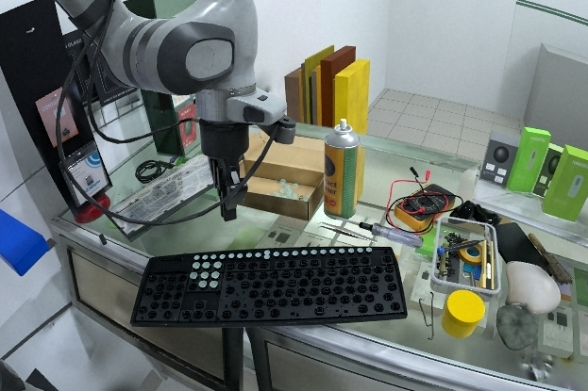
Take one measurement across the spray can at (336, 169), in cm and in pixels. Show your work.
Actual size ≈ 6.2 cm
Edge pixels: (323, 169), (358, 169)
Size in pixels = 358 - 323 = 35 px
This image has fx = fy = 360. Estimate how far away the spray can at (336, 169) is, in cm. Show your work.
Depth = focal length × actual size / size in pixels = 360 × 6.2 / 35 = 63.8 cm
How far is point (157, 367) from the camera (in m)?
1.23
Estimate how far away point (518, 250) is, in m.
0.61
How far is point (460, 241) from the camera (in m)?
0.63
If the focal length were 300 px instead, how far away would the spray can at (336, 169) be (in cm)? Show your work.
Depth = focal length × actual size / size in pixels = 300 × 6.2 / 35 = 53.1 cm
